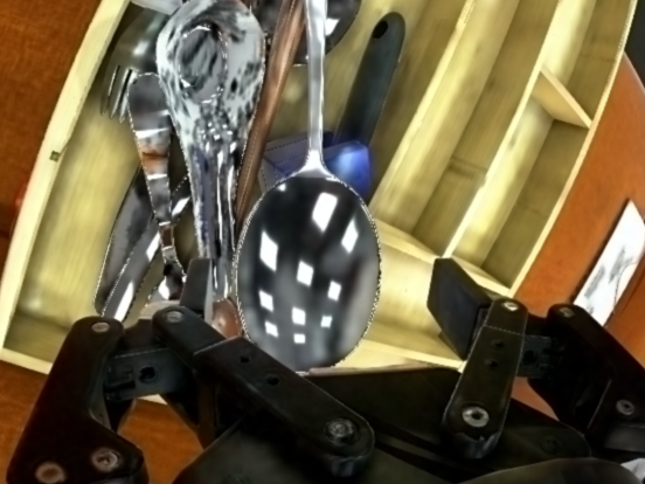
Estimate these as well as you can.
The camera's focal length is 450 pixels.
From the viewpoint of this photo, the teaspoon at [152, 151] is 179 millimeters away.
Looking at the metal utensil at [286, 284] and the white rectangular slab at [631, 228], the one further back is the white rectangular slab.
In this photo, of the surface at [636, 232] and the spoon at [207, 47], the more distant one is the surface at [636, 232].
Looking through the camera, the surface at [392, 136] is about 218 millimeters away.
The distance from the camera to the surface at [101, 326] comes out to 99 millimeters.
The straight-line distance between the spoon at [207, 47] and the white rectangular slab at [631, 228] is 761 millimeters.
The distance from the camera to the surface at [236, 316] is 219 millimeters.
